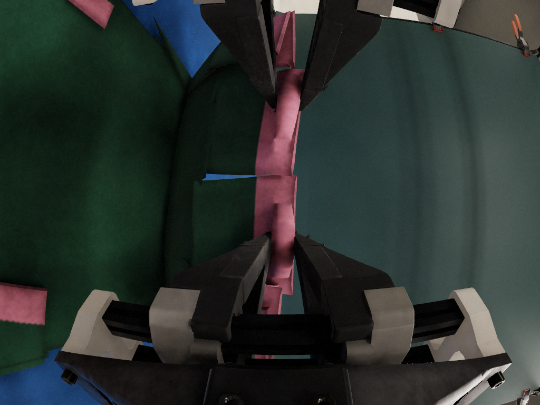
depth diff the spot at (95, 24) - the spot at (31, 184)	23 millimetres.
measured depth of the spot at (175, 103)	255 millimetres.
the spot at (25, 208) depth estimate	101 millimetres.
